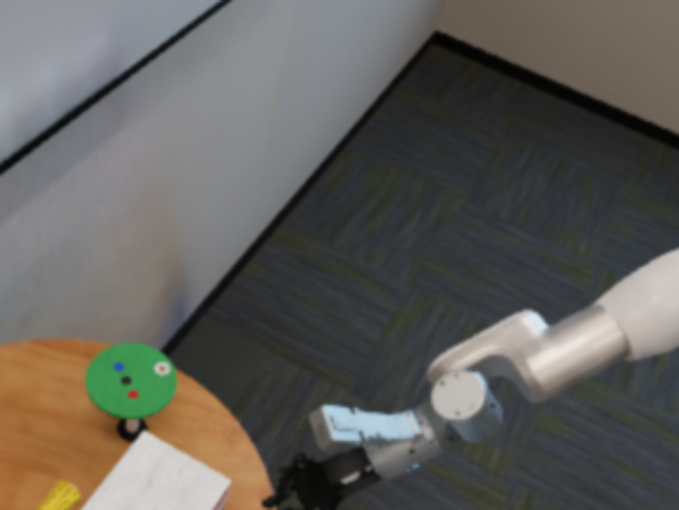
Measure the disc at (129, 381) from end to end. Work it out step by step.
Physical size ≈ 11.7 cm
Edges: (85, 381), (175, 381)
Size in pixels = 175 - 85 = 90 px
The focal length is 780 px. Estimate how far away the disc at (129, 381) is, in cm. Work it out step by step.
Distance from the camera = focal length · physical size / size in pixels = 780 · 11.7 / 90 = 101.4 cm
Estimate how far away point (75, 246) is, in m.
1.36
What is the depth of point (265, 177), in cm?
216.2
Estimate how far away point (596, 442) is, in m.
2.18
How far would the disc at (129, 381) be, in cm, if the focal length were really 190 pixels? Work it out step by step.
Distance from the camera = focal length · physical size / size in pixels = 190 · 11.7 / 90 = 24.7 cm
